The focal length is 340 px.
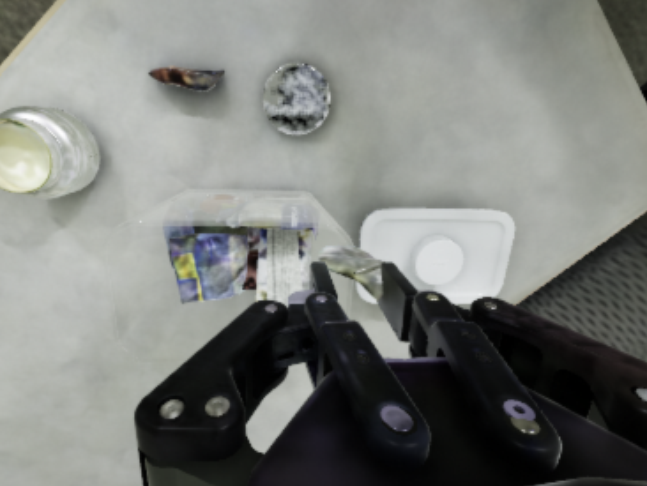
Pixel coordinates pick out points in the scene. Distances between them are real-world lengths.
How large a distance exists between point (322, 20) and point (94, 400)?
499 mm

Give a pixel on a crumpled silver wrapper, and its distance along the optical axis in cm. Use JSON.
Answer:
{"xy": [333, 257], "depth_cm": 17.3}

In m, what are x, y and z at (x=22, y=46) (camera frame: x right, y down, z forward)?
(-0.273, -0.177, 0.265)

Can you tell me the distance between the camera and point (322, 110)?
1.032ft

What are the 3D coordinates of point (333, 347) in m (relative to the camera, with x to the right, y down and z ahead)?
(0.001, 0.027, 0.091)

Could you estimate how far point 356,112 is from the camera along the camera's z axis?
1.091 feet

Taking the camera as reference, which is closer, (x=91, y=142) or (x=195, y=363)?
(x=195, y=363)

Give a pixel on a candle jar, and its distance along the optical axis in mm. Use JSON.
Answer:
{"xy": [32, 135], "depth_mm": 251}

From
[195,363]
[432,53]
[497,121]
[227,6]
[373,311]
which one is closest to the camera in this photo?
[195,363]

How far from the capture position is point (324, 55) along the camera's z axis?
310 mm

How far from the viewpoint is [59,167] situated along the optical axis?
0.844ft

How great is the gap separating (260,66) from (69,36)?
171 millimetres

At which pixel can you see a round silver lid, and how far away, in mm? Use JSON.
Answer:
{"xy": [308, 99], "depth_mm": 309}

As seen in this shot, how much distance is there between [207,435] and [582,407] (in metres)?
0.108

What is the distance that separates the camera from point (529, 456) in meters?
0.067

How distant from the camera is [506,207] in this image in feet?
1.294

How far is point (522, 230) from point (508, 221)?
0.058m

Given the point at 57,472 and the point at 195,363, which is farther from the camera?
the point at 57,472

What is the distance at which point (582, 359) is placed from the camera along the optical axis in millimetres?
103

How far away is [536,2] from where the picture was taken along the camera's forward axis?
0.326m
